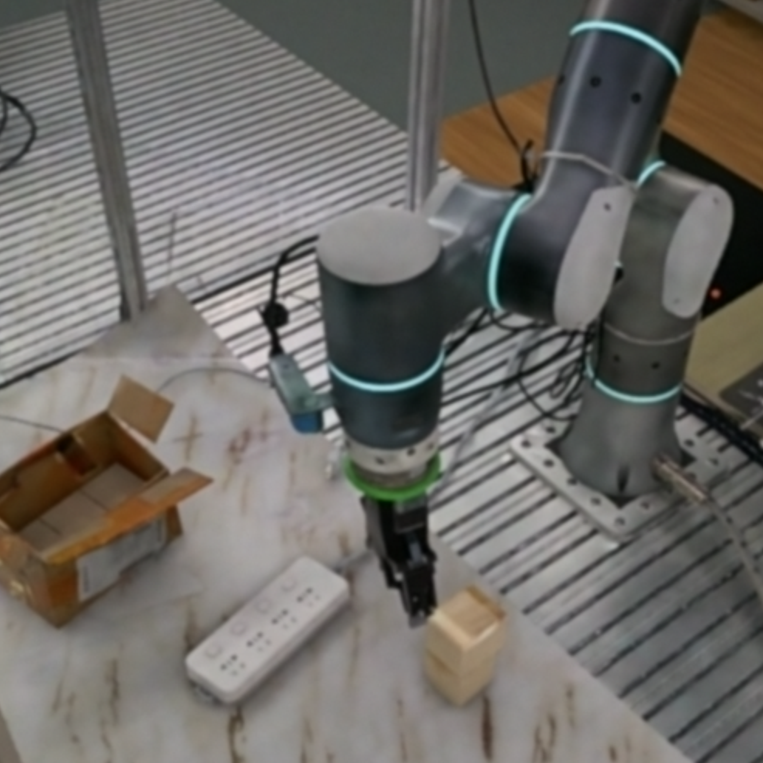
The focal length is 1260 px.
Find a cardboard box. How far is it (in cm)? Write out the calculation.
Position in the image: (88, 557)
Edge pixels: (44, 442), (142, 564)
Size in the image = sqrt((142 - 44)^2 + (564 - 442)^2) = 156 px
Actual size ≈ 18.2 cm
Depth = focal length * actual size / size in the image = 1260 * 18.2 / 156 = 147.0 cm
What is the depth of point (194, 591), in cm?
151.7
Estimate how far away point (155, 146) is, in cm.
224.6
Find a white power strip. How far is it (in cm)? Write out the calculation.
Position in the image: (226, 656)
Edge pixels: (196, 694), (346, 560)
Size in the image = sqrt((346 - 196)^2 + (694 - 560)^2) = 201 px
Actual size ≈ 24.4 cm
Depth = focal length * actual size / size in the image = 1260 * 24.4 / 201 = 153.0 cm
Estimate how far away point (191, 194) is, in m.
2.15
